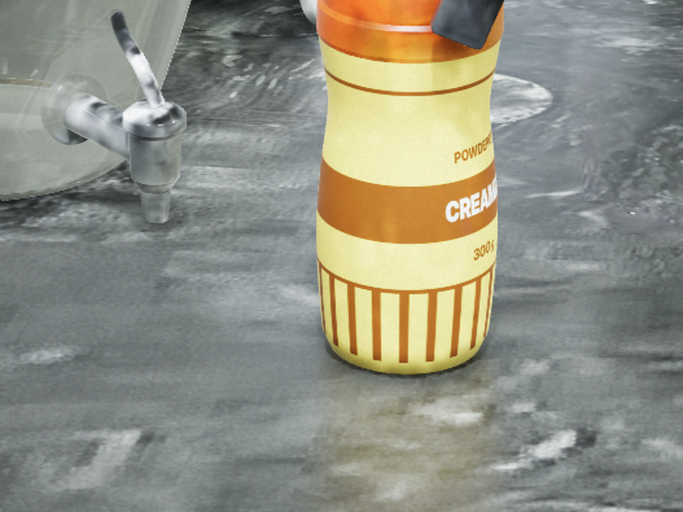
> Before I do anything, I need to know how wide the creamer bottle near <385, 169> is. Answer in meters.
0.072 m.
